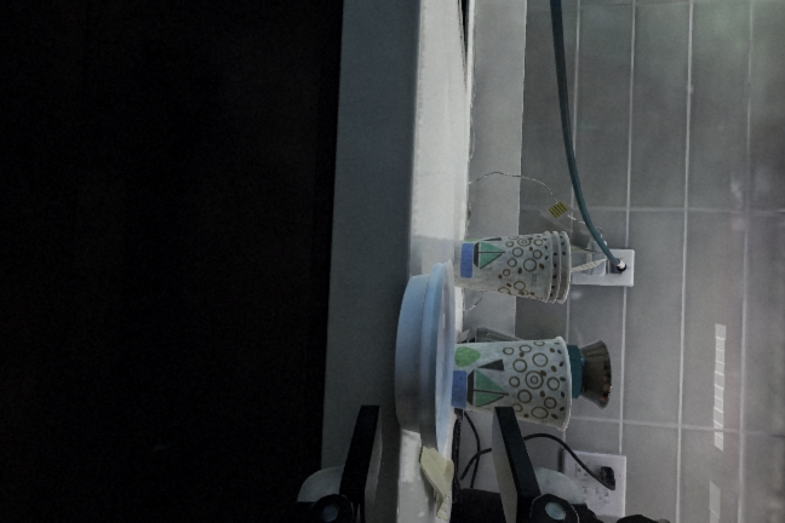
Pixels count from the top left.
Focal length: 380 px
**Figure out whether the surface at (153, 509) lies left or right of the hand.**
Left

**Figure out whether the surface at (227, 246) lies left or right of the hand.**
Left

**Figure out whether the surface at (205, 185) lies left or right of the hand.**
Left

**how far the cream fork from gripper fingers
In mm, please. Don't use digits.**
One hundred forty-nine millimetres

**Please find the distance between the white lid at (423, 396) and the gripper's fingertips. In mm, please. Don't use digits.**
Twelve millimetres

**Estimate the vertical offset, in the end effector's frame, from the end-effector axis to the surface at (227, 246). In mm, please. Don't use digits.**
Up by forty-nine millimetres

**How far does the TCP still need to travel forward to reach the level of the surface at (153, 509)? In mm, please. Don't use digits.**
Fifteen millimetres

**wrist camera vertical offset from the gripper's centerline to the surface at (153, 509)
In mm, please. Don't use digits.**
Down by sixty-three millimetres

